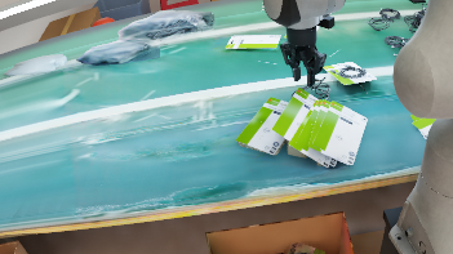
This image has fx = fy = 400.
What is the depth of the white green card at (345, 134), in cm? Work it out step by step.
True size ≈ 10.0 cm
Edge pixels: (321, 122), (359, 141)
Size in pixels = √((359 − 321)² + (141 − 122)²) = 42 px
Distance from the camera = focal length × true size ÷ size in pixels = 400 × 10.0 ÷ 42 = 95.2 cm
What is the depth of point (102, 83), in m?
1.298
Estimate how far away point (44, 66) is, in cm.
143.1
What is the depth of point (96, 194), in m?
0.886
